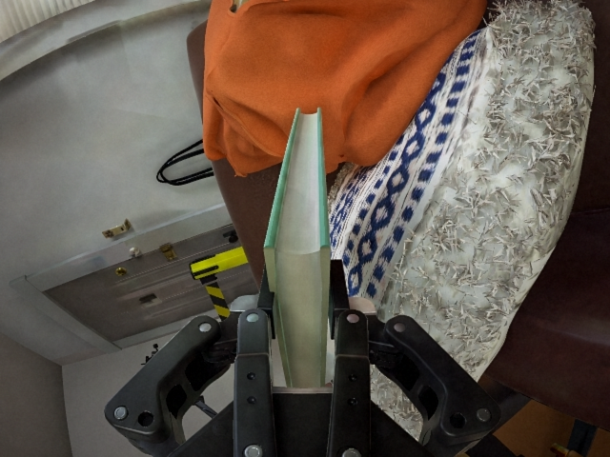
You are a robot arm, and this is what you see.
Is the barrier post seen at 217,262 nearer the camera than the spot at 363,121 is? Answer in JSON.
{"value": false}
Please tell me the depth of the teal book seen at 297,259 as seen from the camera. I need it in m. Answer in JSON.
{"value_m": 0.126}
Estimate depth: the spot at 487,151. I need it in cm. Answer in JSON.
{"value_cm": 22.3}
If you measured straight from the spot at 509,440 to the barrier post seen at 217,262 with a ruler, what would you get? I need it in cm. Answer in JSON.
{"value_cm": 163.1}
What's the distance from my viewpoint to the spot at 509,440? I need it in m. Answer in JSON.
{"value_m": 1.036}
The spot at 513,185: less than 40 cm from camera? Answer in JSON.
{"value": true}
